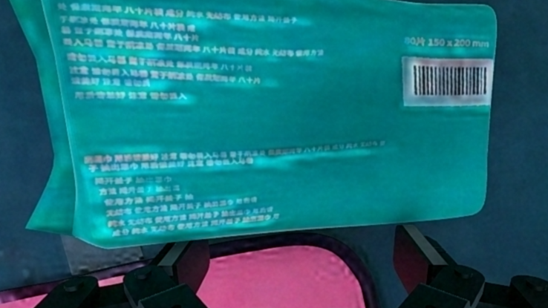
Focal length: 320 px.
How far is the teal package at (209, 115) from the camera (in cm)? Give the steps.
Physical size ≈ 18.3 cm
Edge pixels: (44, 104), (488, 134)
Size in the image = √((488 - 44)² + (134 - 104)²) = 445 px
Depth = focal length · physical size / size in the image = 320 · 18.3 / 445 = 13.2 cm
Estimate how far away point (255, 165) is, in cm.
12.1
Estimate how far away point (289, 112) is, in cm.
12.0
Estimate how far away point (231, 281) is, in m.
0.194
